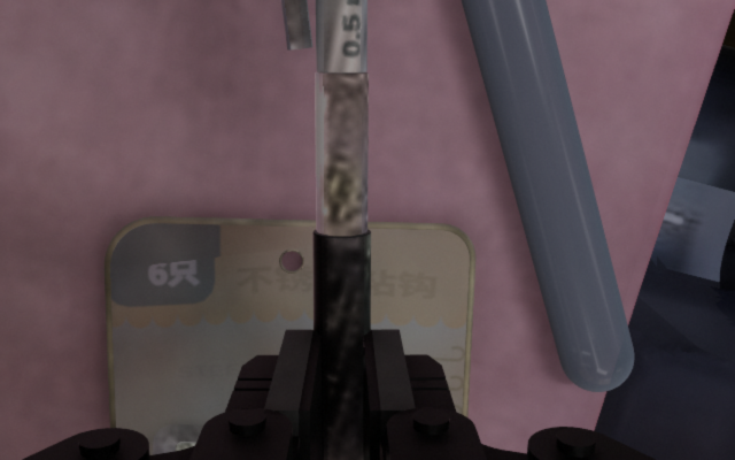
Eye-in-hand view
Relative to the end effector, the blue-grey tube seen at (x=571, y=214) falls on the right.
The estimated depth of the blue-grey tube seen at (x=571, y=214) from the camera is 8 inches.
